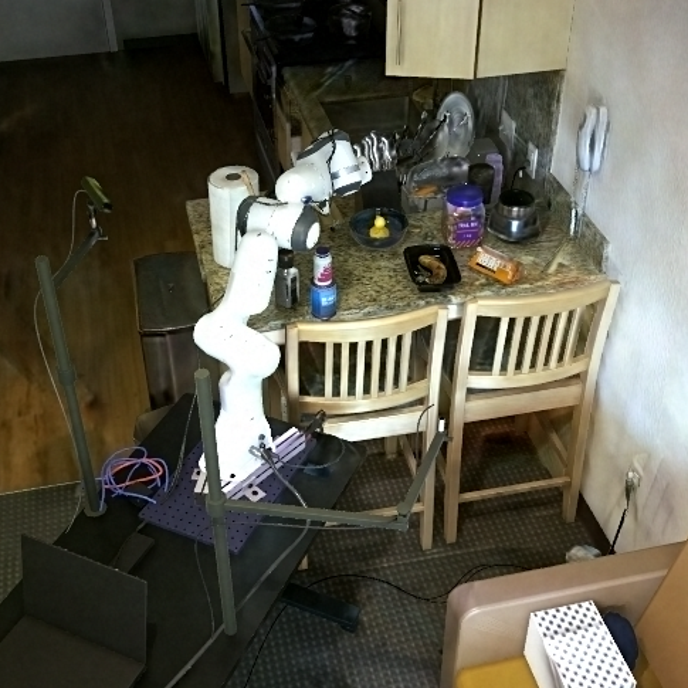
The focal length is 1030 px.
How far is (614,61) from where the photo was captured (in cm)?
294.1

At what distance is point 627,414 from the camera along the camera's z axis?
319.5cm

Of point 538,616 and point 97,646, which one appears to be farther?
point 538,616

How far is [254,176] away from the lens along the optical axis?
3112 mm

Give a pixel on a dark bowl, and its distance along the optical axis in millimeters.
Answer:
(362,233), 3366 millimeters

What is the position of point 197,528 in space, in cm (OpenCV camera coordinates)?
(-37.6, 47.4, 265.5)

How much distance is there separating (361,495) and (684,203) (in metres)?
1.64

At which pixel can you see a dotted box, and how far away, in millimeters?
[579, 666], 2455 millimeters

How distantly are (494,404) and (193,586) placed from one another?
1.22 metres

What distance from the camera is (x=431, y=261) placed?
3189mm

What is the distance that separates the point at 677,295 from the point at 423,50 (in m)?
1.08

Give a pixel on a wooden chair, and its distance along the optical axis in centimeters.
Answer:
(532,368), 335.2 centimeters

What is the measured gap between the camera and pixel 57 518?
3685 millimetres

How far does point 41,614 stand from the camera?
240.9 centimetres

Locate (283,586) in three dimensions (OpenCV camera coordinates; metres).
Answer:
(-0.149, 0.592, 2.518)

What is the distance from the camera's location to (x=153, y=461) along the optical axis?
9.208ft

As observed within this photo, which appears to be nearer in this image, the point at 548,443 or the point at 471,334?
the point at 471,334

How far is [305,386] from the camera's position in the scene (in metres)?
3.29

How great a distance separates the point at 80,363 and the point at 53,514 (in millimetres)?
861
